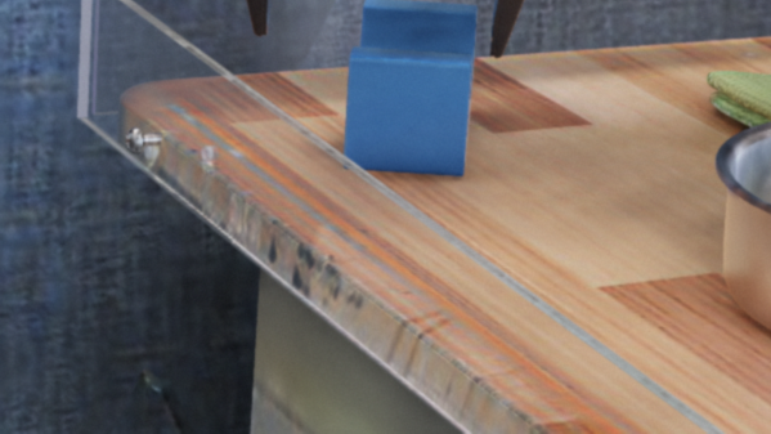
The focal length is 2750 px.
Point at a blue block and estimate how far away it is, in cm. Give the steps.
Position in the image: (425, 40)
Edge pixels: (347, 82), (472, 91)
Size in the image = sqrt((472 - 347)^2 + (91 - 82)^2) = 125 px
Physical size ≈ 3.0 cm
Depth = focal length * physical size / size in the image = 2750 * 3.0 / 125 = 66.0 cm
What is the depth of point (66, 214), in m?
0.802
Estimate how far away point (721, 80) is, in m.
0.746
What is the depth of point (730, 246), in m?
0.599
